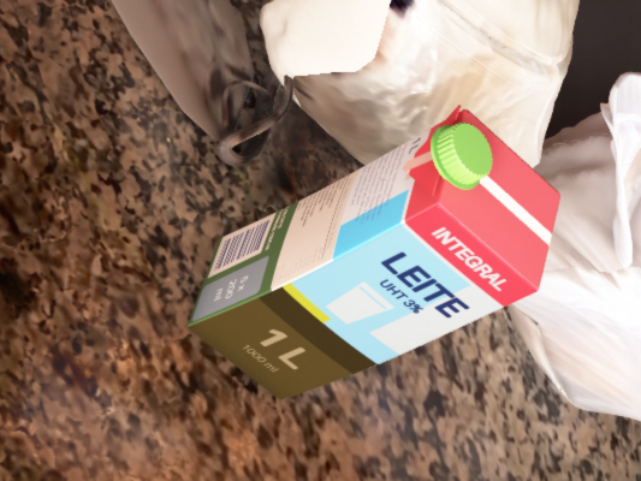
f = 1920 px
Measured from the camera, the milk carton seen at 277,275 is 106.8 cm away.
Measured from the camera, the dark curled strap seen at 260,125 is 118.2 cm away.
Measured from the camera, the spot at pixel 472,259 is 99.9 cm away.
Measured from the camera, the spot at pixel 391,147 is 118.9 cm away.
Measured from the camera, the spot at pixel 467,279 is 101.2 cm away.
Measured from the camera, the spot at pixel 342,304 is 105.3 cm away.
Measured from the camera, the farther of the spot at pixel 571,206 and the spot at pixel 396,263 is the spot at pixel 571,206.
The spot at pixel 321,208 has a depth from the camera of 107.7 cm.
